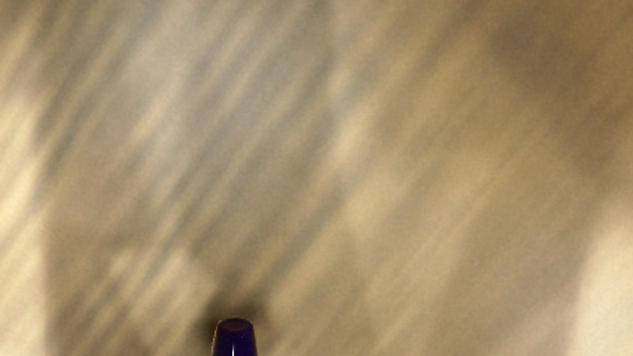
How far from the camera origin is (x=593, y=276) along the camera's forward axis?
161 millimetres

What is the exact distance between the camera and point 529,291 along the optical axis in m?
0.161

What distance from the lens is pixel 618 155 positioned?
0.152m

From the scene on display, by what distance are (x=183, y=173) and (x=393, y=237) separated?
3.7cm

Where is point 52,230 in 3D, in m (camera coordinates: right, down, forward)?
(-0.044, 0.009, 0.154)

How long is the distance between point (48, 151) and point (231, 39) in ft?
0.116

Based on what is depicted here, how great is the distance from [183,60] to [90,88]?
0.62 inches

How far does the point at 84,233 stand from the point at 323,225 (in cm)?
4.0

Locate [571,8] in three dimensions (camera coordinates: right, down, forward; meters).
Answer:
(0.040, -0.026, 0.142)

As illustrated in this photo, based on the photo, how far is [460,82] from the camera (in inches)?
5.75

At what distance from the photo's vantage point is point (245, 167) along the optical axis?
151 mm

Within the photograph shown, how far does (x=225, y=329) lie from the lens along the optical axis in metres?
0.155

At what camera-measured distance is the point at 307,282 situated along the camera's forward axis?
15.9 centimetres

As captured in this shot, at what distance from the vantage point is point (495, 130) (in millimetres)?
149
